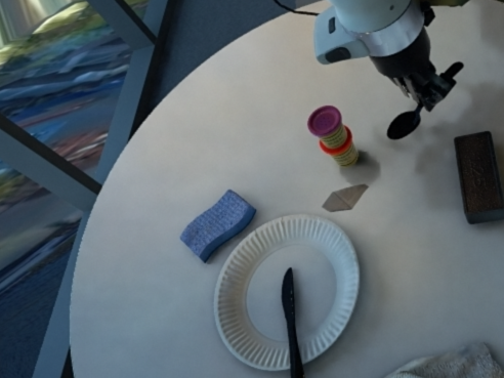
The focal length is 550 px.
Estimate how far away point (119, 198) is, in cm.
100.4
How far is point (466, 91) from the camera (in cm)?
84.2
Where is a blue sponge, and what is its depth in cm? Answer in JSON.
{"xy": [235, 207], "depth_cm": 86.5}
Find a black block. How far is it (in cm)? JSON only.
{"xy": [472, 181], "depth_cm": 72.7}
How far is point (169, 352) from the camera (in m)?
0.797
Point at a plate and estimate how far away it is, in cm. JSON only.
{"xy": [246, 287], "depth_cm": 80.3}
